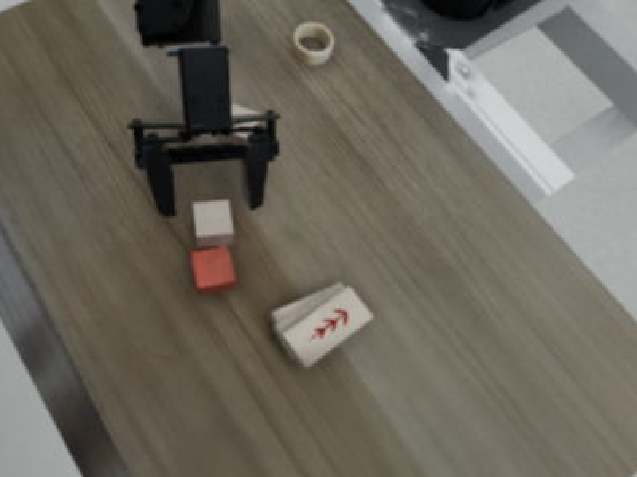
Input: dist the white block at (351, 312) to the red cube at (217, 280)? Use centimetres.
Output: A string stretched from the white block at (351, 312) to the red cube at (217, 280) would measure 9.8 cm.
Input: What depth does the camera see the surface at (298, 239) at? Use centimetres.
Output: The distance between the lens and the surface at (298, 239) is 37.2 cm.
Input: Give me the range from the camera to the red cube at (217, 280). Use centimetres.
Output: The camera sees the red cube at (217, 280) at a depth of 31.4 cm.
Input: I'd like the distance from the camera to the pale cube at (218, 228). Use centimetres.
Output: The depth of the pale cube at (218, 228) is 32.7 cm.
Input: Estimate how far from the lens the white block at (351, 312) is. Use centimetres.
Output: Seen from the camera, the white block at (351, 312) lies at a depth of 31.6 cm.
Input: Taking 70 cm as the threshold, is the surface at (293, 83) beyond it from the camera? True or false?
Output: False.
